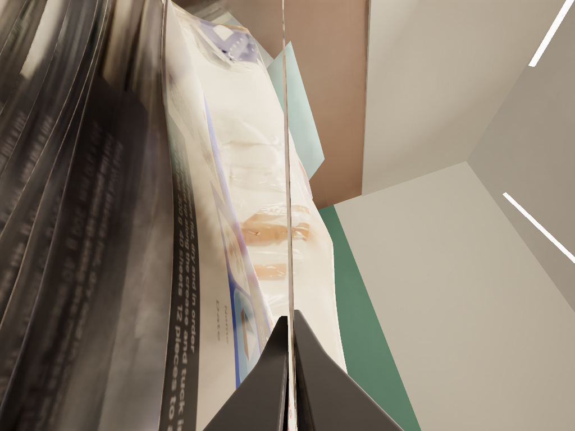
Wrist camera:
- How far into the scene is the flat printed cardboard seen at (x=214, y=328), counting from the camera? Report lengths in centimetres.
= 16.0
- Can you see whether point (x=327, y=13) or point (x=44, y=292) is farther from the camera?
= point (x=327, y=13)
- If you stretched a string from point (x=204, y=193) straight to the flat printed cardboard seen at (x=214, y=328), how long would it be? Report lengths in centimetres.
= 11.0
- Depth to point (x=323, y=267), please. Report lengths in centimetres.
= 61.0
